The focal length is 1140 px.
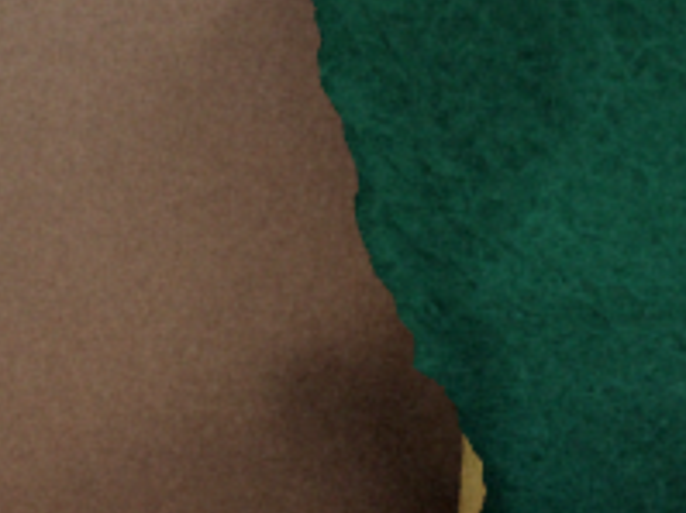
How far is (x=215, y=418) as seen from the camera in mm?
122

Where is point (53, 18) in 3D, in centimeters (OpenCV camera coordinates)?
(-2.5, -2.1, 10.9)

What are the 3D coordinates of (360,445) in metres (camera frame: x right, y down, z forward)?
(0.002, 0.019, 0.120)

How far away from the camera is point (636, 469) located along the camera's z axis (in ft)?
0.294

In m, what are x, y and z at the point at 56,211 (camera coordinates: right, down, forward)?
(-0.026, -0.005, 0.117)

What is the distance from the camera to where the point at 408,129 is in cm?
7.2

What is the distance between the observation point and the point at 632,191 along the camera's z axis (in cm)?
7.0

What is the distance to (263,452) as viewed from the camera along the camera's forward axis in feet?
0.402

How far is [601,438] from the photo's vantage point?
0.088 meters

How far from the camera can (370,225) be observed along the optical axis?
7.7cm

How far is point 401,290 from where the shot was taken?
0.079m

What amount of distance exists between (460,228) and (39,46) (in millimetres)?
52

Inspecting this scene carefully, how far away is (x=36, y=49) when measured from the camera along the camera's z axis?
0.110 m
